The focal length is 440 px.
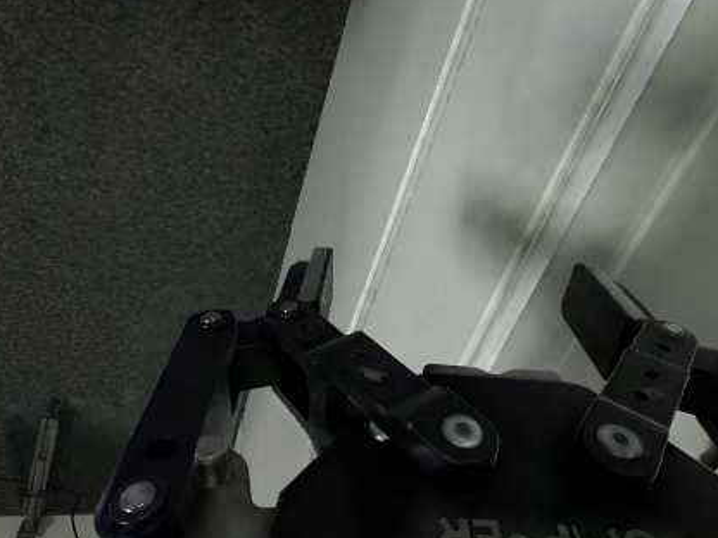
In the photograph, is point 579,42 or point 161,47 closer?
point 579,42

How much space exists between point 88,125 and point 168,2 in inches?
11.71

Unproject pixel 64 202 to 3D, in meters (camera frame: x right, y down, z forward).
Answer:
(-0.650, -0.148, 0.977)

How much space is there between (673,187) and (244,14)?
3.005 feet

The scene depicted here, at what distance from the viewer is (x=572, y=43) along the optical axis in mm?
227

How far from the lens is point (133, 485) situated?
69mm

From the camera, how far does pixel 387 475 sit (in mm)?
75

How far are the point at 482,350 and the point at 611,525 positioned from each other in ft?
0.741

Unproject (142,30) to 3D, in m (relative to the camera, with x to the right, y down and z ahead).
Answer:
(-0.419, -0.464, 0.844)

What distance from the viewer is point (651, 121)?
6.84 inches

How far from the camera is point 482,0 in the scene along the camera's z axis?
1.178 ft

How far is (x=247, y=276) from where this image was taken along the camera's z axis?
1163 mm

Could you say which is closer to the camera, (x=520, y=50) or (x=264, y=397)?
(x=520, y=50)

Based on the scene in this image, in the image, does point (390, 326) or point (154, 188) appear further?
point (154, 188)

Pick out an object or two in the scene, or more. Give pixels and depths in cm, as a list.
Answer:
- cabinet drawer (558, 19): 24.0 cm

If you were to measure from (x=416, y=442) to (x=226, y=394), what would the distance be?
4.8 centimetres

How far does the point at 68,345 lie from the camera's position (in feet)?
3.798

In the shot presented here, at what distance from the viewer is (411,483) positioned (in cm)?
7.3
